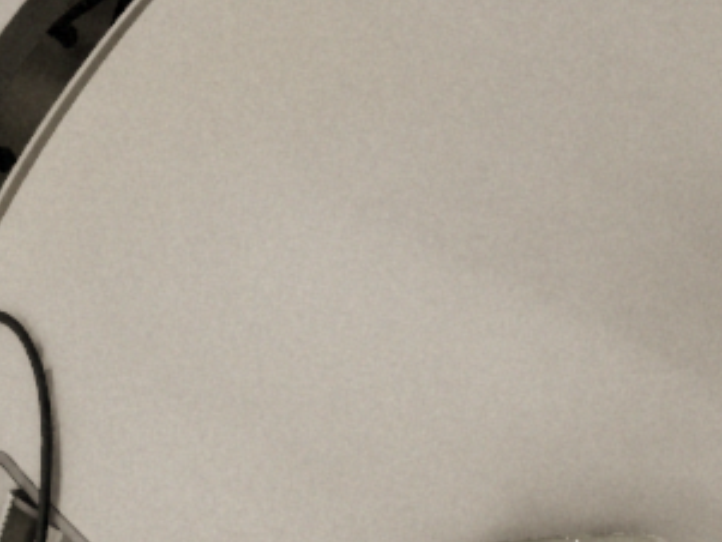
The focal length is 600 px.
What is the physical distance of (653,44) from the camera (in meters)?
0.278

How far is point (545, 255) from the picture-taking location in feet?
0.851

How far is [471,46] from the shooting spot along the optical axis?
1.009 feet

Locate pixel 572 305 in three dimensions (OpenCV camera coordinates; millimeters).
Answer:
(92, 15, 249)

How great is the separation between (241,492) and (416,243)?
0.145m

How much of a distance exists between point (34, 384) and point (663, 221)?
359 millimetres

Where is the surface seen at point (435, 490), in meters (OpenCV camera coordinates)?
(0.029, 0.094, 0.242)

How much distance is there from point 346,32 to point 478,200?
0.139 meters

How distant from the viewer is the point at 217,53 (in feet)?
1.181

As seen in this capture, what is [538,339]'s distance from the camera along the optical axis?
9.80 inches

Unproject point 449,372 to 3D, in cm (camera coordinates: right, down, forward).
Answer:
(3.8, 4.5, 25.6)

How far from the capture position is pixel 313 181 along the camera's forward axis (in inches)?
12.08

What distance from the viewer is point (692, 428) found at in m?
0.217

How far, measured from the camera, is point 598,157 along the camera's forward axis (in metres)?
0.267

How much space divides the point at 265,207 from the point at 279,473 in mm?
133

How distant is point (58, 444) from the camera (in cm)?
30.8
